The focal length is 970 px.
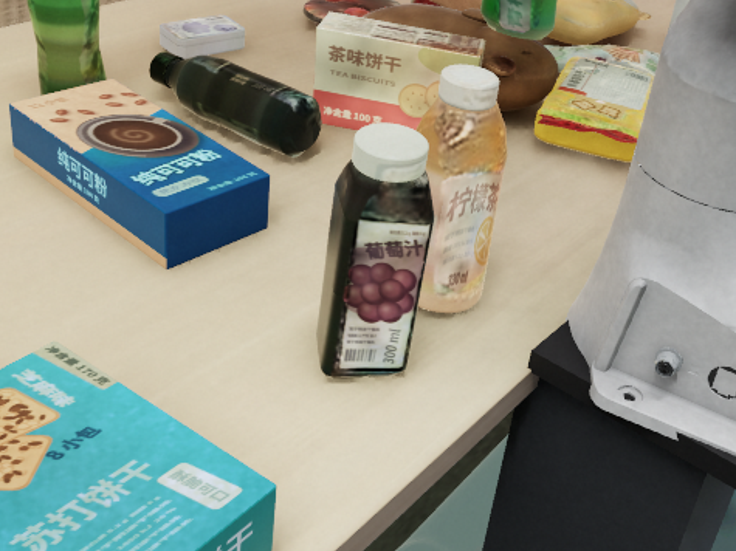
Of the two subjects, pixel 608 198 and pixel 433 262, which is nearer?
pixel 433 262

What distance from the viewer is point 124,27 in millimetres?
1068

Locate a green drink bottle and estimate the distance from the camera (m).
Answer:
[67,51], 0.850 m

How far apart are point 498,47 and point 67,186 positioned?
0.416 meters

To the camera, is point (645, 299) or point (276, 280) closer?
point (645, 299)

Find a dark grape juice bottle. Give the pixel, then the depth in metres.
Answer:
[380, 339], 0.606 metres

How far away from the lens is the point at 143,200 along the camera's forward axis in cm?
69.1

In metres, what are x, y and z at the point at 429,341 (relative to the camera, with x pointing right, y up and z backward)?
(0.043, -0.044, -0.664)

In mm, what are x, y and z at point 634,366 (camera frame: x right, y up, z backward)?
(171, -58, -611)

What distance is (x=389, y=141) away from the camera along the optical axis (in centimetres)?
54.6

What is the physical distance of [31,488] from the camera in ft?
1.511

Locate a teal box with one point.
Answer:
[28, 488]

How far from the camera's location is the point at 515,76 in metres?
0.909

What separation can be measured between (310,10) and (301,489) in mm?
707

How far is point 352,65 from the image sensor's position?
879 millimetres

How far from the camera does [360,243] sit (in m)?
0.561

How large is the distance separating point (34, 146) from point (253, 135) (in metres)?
0.175

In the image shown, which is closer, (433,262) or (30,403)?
(30,403)

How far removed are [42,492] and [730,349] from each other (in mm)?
382

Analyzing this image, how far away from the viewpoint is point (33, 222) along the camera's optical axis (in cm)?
74.0
